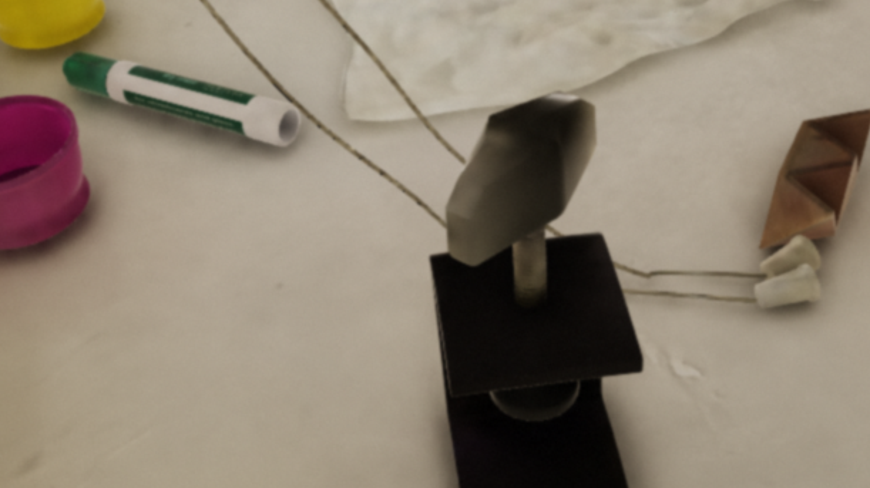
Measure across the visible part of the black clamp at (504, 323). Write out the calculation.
Physical span ≈ 4.8 cm
Endpoints: (437, 332), (627, 308)
Apparent span = sqrt((627 - 437)^2 + (332 - 308)^2) = 192 px
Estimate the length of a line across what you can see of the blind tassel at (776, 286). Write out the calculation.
Physical span ≈ 2.0 cm
Endpoints: (754, 290), (818, 281)
Apparent span = sqrt((818 - 754)^2 + (290 - 281)^2) = 65 px
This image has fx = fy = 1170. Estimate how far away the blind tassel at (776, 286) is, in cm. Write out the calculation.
Depth = focal length * physical span / apparent span = 1170 * 2.0 / 65 = 36.0 cm
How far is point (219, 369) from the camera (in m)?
0.392
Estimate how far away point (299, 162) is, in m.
0.472
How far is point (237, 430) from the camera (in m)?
0.371
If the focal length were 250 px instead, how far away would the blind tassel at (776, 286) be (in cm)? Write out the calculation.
Depth = focal length * physical span / apparent span = 250 * 2.0 / 65 = 7.7 cm
